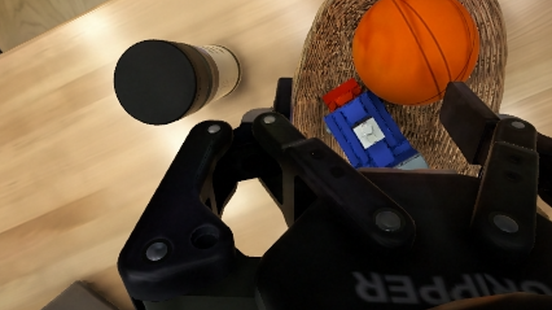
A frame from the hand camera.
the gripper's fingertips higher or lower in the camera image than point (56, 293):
higher
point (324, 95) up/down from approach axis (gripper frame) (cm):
down 5.8
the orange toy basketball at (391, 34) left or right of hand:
right
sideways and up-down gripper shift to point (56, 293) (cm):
left 29.1; down 26.7
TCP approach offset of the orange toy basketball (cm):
5.7
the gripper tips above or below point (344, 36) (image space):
below
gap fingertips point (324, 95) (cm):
11.9
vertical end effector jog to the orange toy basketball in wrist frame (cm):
up 1.0
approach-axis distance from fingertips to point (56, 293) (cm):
4.3
